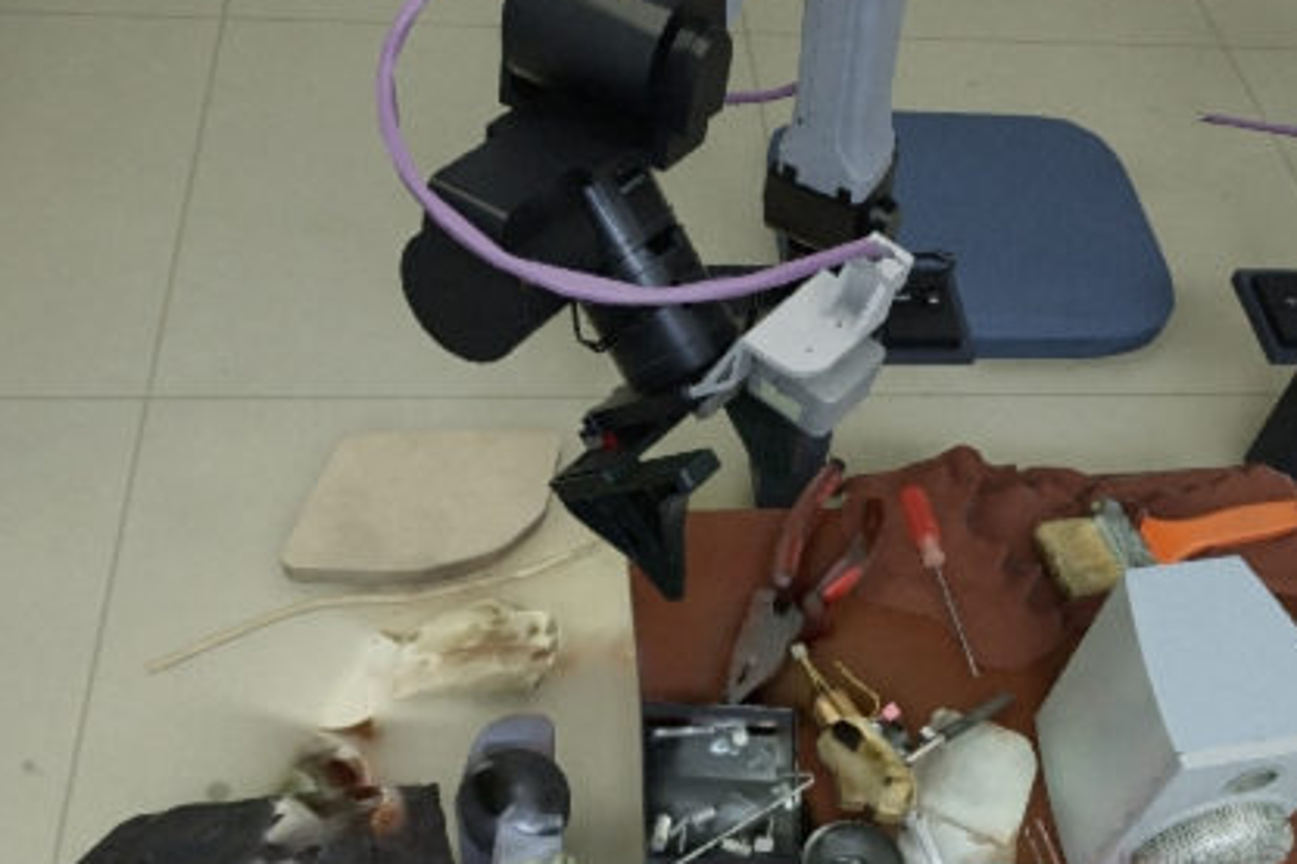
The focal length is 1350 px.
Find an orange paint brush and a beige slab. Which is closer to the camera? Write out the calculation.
Orange paint brush: at (1080, 572), depth ≈ 87.1 cm
Beige slab: at (397, 538), depth ≈ 108.8 cm
Depths: 87.1 < 108.8
Closer to the camera: orange paint brush
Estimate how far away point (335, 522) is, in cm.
109.1
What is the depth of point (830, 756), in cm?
77.1
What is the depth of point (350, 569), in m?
1.067
